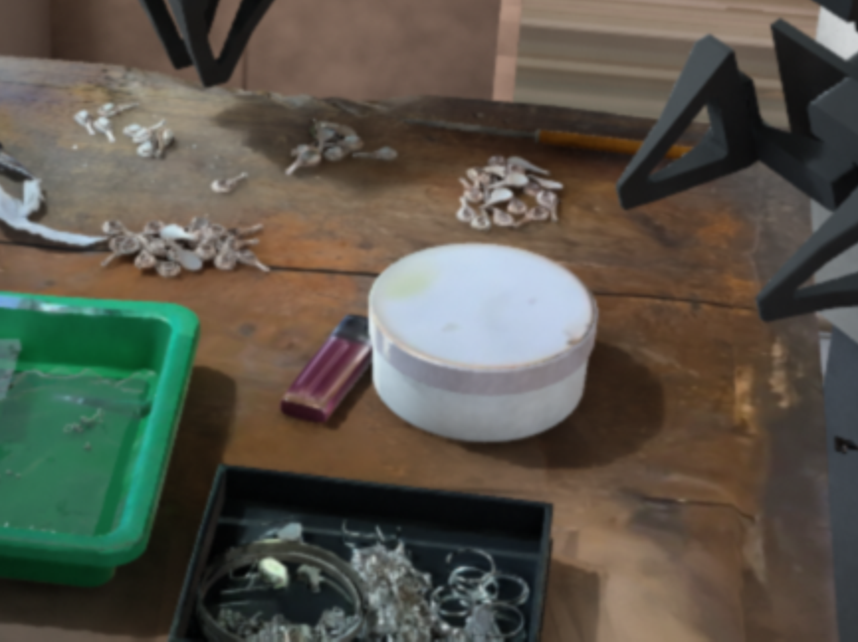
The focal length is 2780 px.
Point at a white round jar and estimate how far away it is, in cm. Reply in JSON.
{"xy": [446, 409], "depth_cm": 125.4}
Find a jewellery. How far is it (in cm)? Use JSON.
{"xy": [375, 565], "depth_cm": 116.0}
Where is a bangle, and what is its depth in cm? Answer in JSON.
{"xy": [312, 547], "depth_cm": 116.2}
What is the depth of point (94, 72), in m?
1.528
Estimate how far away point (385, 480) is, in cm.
123.7
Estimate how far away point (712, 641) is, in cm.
115.8
